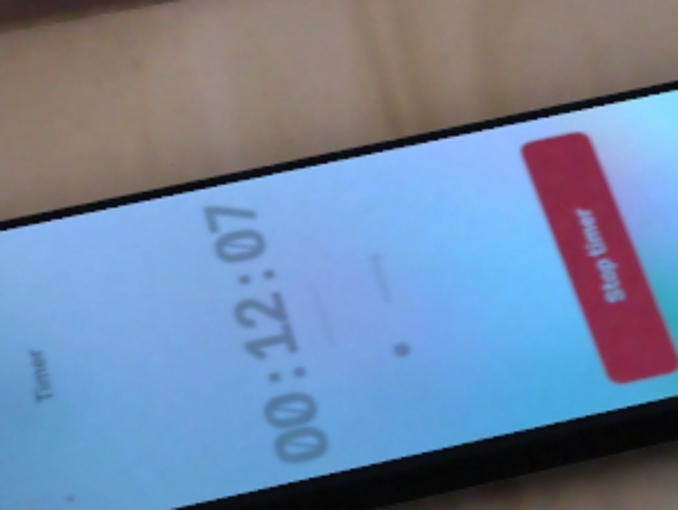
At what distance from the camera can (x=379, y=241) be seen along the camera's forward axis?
0.589 m

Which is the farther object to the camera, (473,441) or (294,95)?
(294,95)

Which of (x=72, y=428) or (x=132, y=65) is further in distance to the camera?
(x=132, y=65)

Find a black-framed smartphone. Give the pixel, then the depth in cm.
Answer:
[577, 268], 58.4 cm

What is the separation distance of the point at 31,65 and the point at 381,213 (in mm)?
83

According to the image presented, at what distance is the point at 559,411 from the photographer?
565 mm

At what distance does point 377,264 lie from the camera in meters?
0.586

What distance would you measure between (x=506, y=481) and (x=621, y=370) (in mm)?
28

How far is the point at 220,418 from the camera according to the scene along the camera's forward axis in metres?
0.565

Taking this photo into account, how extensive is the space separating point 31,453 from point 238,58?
0.351ft

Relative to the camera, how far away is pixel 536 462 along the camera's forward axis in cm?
56.5

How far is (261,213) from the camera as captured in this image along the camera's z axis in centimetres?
59.4

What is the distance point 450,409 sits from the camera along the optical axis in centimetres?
56.6

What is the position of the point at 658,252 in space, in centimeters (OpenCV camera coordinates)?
(5.8, 0.0, 58.6)

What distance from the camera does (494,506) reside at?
1.857ft

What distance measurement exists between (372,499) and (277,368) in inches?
1.18

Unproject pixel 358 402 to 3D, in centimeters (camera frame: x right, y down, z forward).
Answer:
(0.3, 2.6, 56.7)
